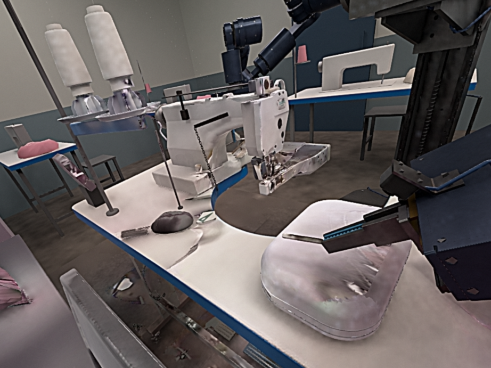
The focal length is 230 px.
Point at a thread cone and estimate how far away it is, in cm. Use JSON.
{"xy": [66, 49], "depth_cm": 46.1}
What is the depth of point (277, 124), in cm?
55.3
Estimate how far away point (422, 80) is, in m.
0.782
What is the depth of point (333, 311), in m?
0.258
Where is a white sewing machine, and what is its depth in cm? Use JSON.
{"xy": [194, 172], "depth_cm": 75.8}
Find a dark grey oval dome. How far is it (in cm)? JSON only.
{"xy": [166, 227], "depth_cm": 55.8}
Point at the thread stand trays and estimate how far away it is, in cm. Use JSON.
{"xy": [117, 116], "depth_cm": 42.2}
